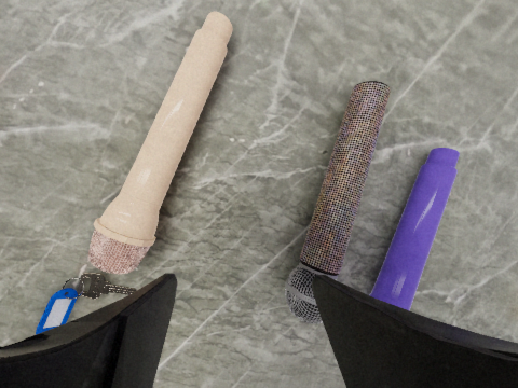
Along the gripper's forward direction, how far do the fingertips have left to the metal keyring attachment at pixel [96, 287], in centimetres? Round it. approx. 5 cm
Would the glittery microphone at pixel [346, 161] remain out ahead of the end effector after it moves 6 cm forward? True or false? true
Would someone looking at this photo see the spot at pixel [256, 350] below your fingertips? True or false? true
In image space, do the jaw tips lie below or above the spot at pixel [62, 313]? above
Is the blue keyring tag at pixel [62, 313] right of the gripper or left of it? left
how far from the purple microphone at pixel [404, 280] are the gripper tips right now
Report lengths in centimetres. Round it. approx. 20 cm
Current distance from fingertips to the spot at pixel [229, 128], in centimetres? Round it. approx. 15 cm
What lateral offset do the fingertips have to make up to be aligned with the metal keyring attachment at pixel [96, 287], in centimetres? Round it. left: 13 cm
